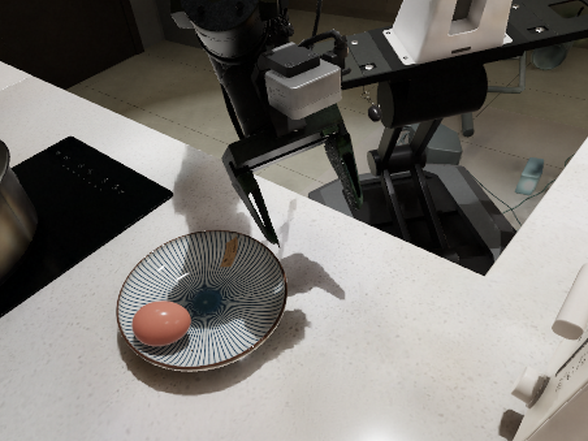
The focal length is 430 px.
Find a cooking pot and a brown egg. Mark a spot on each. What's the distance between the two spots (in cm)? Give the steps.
Cooking pot: at (8, 219), depth ≈ 52.4 cm
Brown egg: at (156, 331), depth ≈ 40.0 cm
Offset across the image ≈ 23.3 cm
Depth offset = 52.4 - 40.0 = 12.4 cm
Total distance = √(offset across the image² + depth offset²) = √(23.3² + 12.4²) = 26.4 cm
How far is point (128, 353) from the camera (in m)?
0.448
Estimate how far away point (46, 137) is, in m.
0.819
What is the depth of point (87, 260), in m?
0.557
